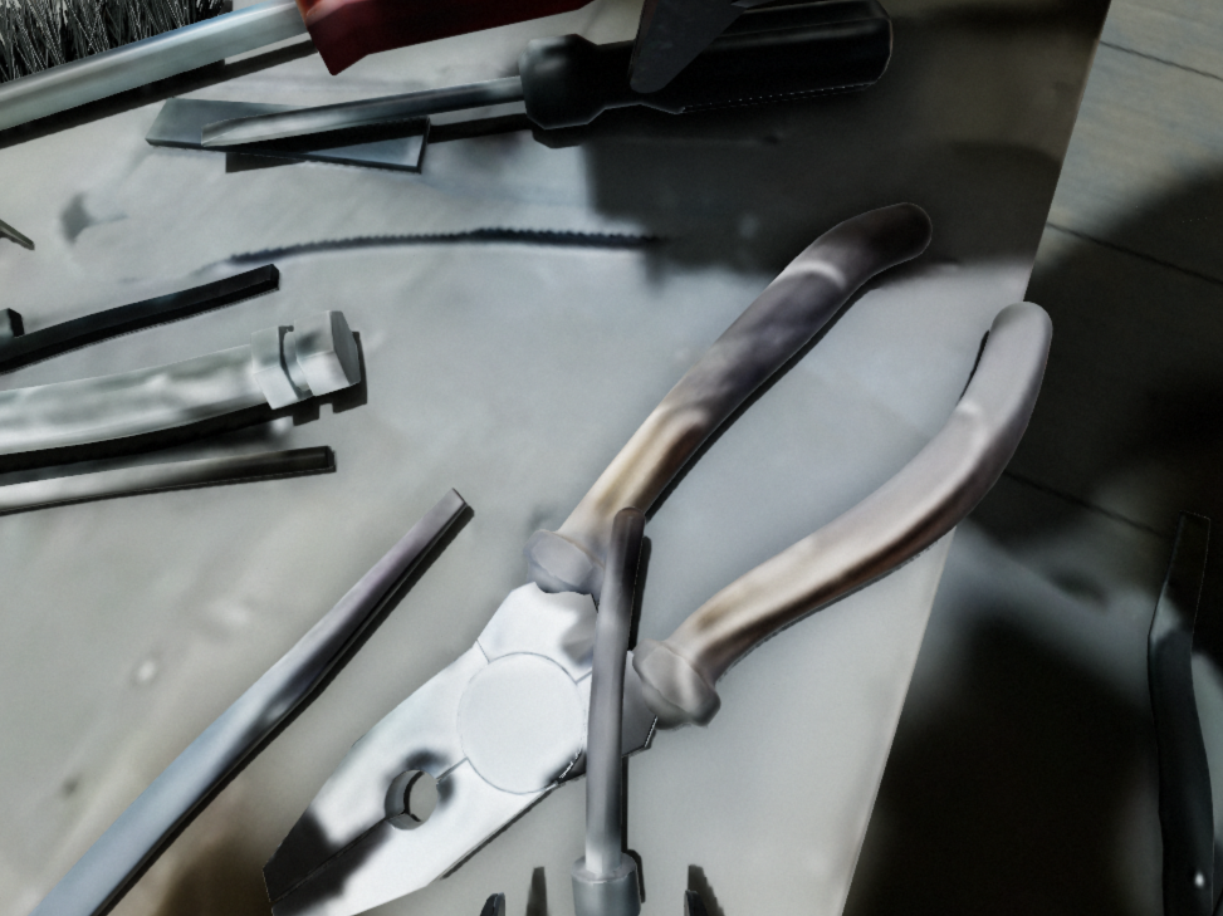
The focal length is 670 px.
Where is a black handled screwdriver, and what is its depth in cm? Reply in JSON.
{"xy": [830, 65], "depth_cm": 16.5}
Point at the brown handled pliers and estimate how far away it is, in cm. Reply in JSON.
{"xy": [529, 680], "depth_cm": 11.6}
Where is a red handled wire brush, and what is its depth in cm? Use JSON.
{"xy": [391, 0], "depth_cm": 17.0}
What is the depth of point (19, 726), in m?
0.125
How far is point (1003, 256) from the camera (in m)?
0.161
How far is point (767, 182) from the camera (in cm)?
16.9
